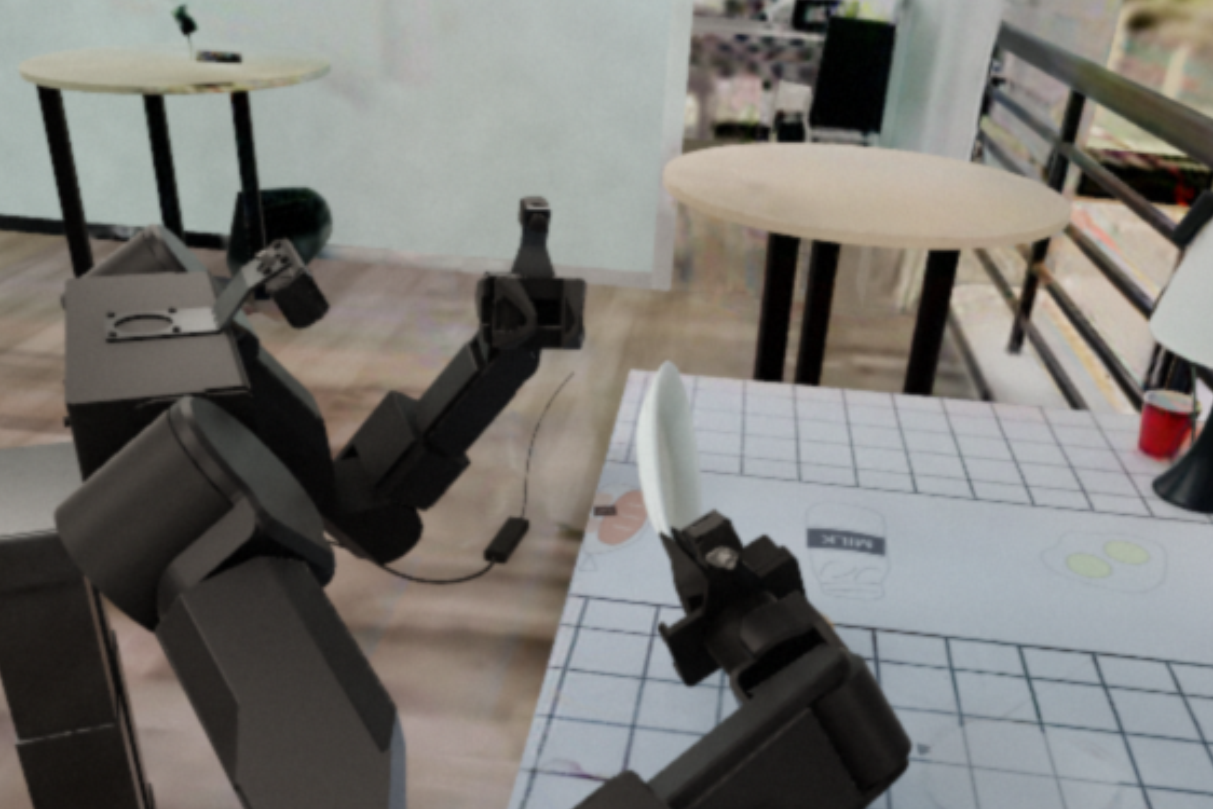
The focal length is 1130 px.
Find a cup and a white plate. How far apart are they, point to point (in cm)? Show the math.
Cup: pixel (1164, 443), depth ≈ 144.4 cm
White plate: pixel (674, 475), depth ≈ 91.2 cm
Difference across the image ≈ 64.5 cm
Depth difference = 144.4 − 91.2 = 53.2 cm
Distance = √(difference across the image² + depth difference²) = √(64.5² + 53.2²) = 83.6 cm
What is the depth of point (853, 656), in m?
0.66
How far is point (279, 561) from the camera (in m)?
0.65
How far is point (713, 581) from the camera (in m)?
0.71
